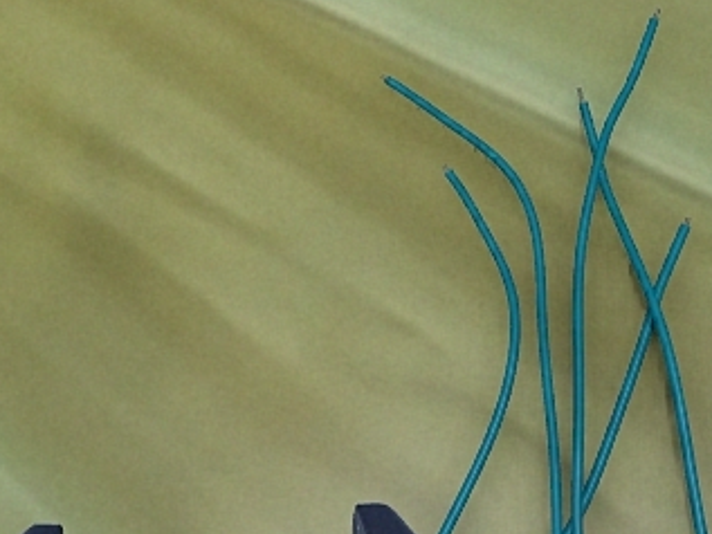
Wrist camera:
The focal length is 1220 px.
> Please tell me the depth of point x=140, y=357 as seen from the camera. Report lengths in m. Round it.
Approximately 0.29 metres.
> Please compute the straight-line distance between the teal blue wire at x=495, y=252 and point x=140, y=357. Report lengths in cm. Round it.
Approximately 9 centimetres.
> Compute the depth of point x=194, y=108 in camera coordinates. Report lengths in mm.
Approximately 312 millimetres.
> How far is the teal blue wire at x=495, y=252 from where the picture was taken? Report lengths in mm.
Approximately 275 millimetres.
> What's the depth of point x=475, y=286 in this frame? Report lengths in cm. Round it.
Approximately 28 centimetres.
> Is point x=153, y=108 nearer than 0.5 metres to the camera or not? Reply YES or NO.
YES.
